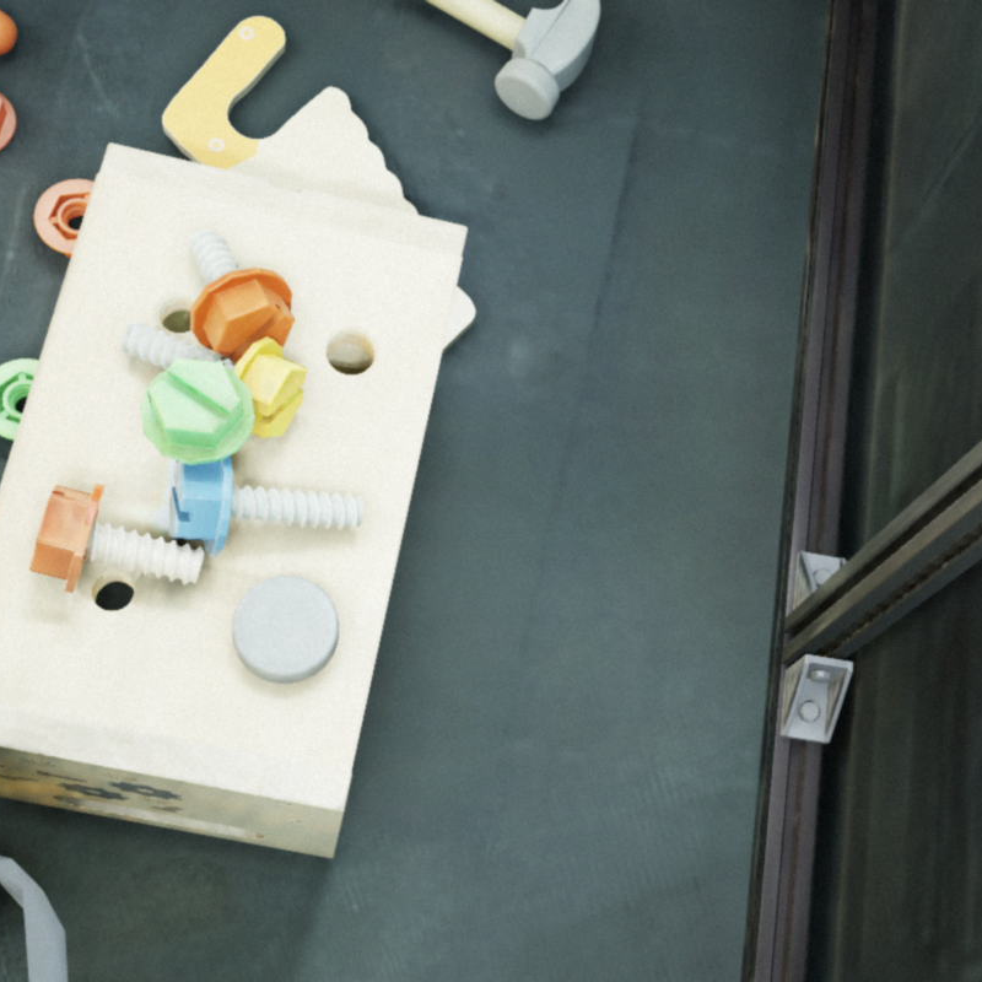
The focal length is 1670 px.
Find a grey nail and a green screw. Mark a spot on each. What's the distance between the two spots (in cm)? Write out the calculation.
Grey nail: pixel (296, 616), depth ≈ 51.3 cm
Green screw: pixel (219, 405), depth ≈ 49.2 cm
Offset across the image ≈ 6.7 cm
Depth offset = 51.3 - 49.2 = 2.1 cm
Straight-line distance = √(offset across the image² + depth offset²) = √(6.7² + 2.1²) = 7.0 cm
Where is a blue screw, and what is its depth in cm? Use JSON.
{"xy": [190, 508], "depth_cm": 49.8}
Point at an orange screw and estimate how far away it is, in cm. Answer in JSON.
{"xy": [73, 539], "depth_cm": 48.9}
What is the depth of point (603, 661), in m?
0.669
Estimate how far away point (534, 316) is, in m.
0.713
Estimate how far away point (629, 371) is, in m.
0.713
